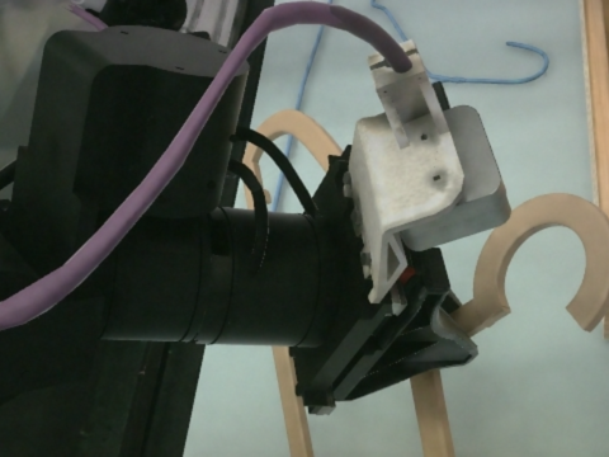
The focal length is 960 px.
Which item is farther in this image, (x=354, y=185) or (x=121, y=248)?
(x=354, y=185)

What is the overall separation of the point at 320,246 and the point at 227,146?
0.063 m

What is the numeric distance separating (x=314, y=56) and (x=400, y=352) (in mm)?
542

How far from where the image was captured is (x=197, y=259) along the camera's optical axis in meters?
0.372

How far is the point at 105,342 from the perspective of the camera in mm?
723

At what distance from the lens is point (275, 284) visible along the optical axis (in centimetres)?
38.3

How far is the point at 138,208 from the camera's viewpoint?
0.831 ft

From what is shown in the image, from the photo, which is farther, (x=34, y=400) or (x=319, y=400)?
(x=34, y=400)

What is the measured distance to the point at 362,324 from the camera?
14.99 inches

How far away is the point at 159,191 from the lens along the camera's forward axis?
25.5 centimetres

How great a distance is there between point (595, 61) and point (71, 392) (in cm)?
48.0

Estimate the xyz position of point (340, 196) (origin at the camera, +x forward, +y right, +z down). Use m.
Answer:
(0.405, 0.015, -0.014)

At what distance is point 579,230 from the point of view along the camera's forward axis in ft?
1.434

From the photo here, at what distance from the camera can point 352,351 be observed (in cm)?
39.9

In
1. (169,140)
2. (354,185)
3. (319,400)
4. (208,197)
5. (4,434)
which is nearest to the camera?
(169,140)

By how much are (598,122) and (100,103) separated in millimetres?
489

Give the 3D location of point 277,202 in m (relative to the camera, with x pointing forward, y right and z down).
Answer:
(0.794, -0.022, -0.021)
